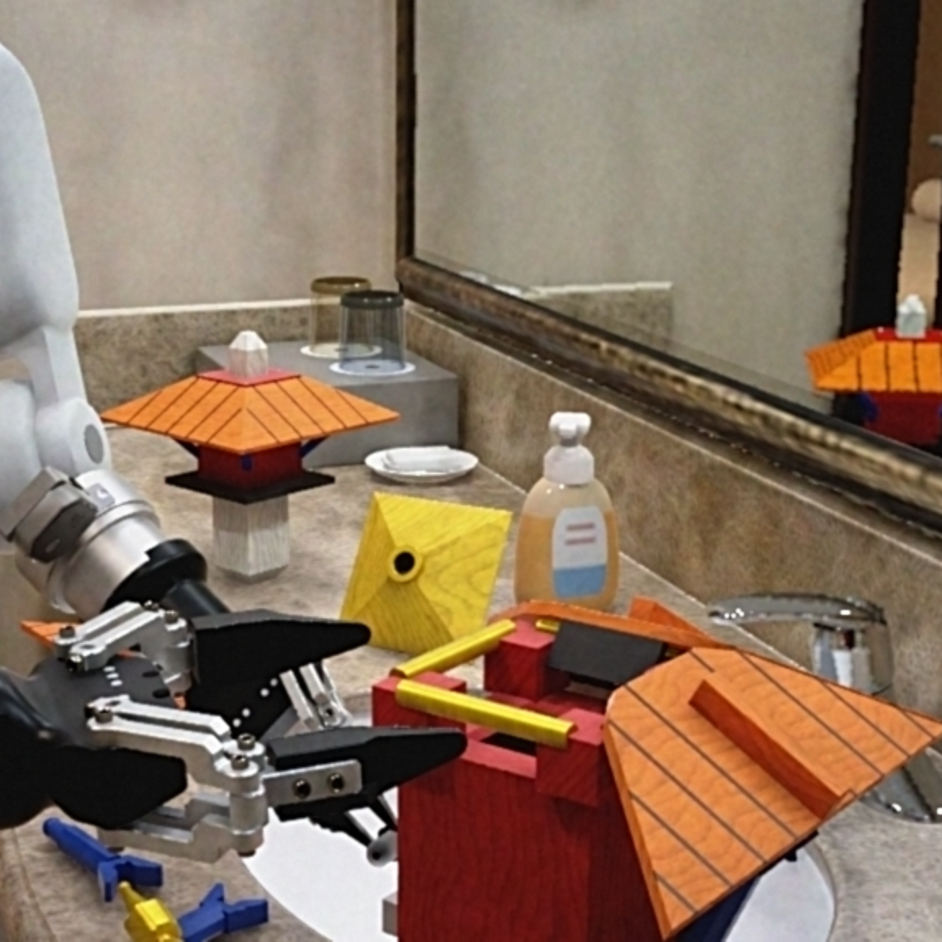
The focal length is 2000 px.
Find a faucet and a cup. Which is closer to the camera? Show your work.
Faucet: at (851, 630), depth ≈ 118.7 cm
Cup: at (385, 332), depth ≈ 203.1 cm
Compare the depths: 118.7 < 203.1
Closer to the camera: faucet
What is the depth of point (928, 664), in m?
1.270
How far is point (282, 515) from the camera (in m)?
1.624
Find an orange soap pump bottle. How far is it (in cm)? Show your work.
Pixel: (561, 524)
Edges: (517, 539), (617, 546)
Apparent span = √((617 − 517)² + (546 − 539)²) = 100 px
Real span ≈ 7.9 cm
Distance = focal length × real span ÷ apparent span = 2000 × 7.9 ÷ 100 = 158.0 cm
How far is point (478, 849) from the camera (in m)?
0.761
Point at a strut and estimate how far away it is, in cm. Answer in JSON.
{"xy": [69, 841], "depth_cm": 110.9}
